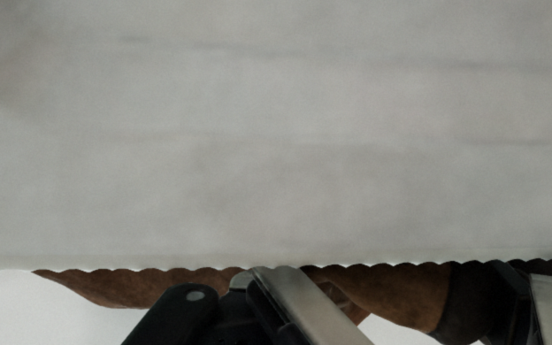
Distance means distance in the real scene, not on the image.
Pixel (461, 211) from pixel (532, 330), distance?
Roughly 1.3in.
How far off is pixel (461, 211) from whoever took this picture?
Roughly 4.1in.
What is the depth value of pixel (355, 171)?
Roughly 3.8in.
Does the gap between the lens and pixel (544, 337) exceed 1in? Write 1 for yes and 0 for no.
1
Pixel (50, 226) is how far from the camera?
Roughly 3.6in.
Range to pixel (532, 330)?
Roughly 4.2in.
